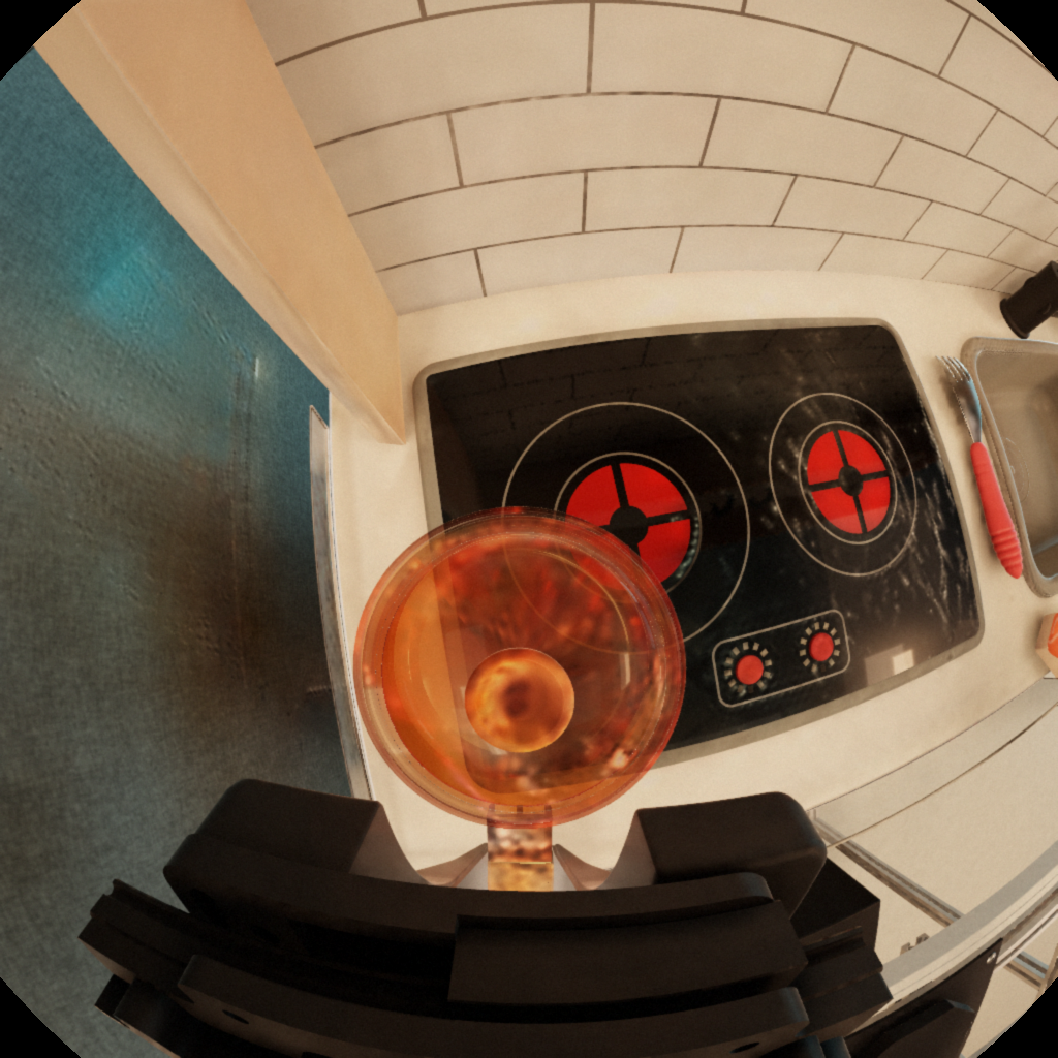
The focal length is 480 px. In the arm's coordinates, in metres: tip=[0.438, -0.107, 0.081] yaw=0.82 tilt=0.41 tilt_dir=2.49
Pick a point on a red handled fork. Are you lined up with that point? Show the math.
Red handled fork: at (1006, 552)
Going straight down, the gripper lands at: (526, 804)
Offset right in the image: about 0.263 m
Offset up in the image: about 0.102 m
Image right, in the arm's axes = (cos(yaw), sin(yaw)) = (cos(0.82), sin(0.82)) = (0.682, 0.731)
Image up, in the arm's axes = (-sin(yaw), cos(yaw)) = (-0.731, 0.682)
Move = offset right * image right + offset up * image up = 0.263 * (0.682, 0.731) + 0.102 * (-0.731, 0.682) = (0.105, 0.262) m
New position = tip + move = (0.438, -0.107) + (0.105, 0.262) = (0.543, 0.155) m
Length of the move = sqrt(0.105^2 + 0.262^2) = 0.282 m
Lined up (within 0.02 m)? 0.282 >= 0.02, so no
